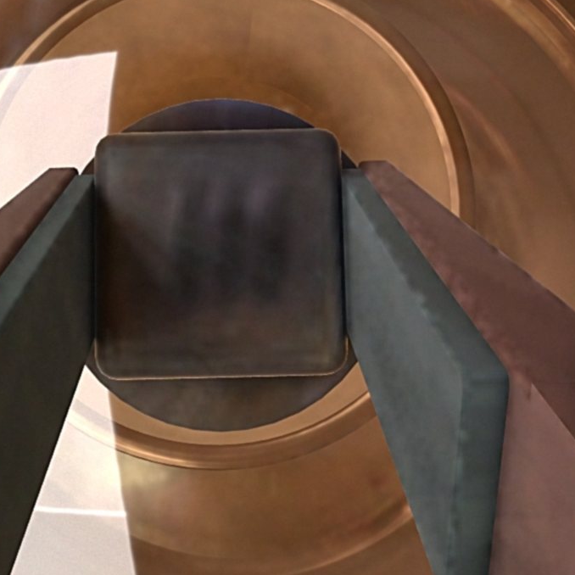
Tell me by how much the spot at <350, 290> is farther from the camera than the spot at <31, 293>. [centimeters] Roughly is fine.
3 centimetres
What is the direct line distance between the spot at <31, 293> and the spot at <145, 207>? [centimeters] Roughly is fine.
3 centimetres
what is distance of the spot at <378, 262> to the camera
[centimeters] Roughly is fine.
8 centimetres
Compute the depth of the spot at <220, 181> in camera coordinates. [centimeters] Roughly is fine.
10 centimetres
